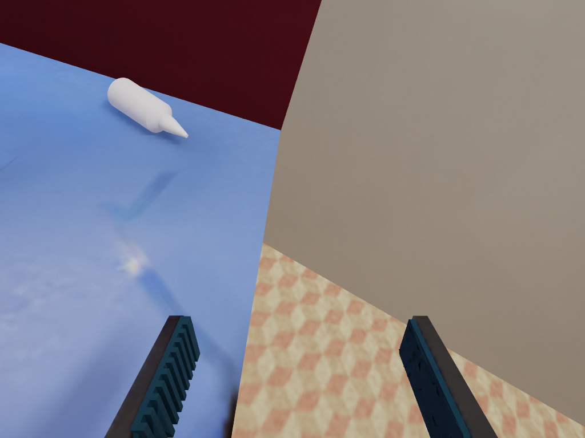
Estimate the camera's range to the surface at (195, 347).
Answer: 116 millimetres
how far away is the white glue bottle @ (154, 114) from the camera in this shot
Answer: 276 millimetres
Please tell me the depth of the surface at (167, 353) as seen from the camera.
Answer: 97 millimetres
Calculate the distance from the surface at (195, 347) to the white glue bottle @ (154, 114).
Answer: 247 millimetres
What depth would a depth sensor at the camera report for the surface at (166, 367)?
Answer: 94 millimetres
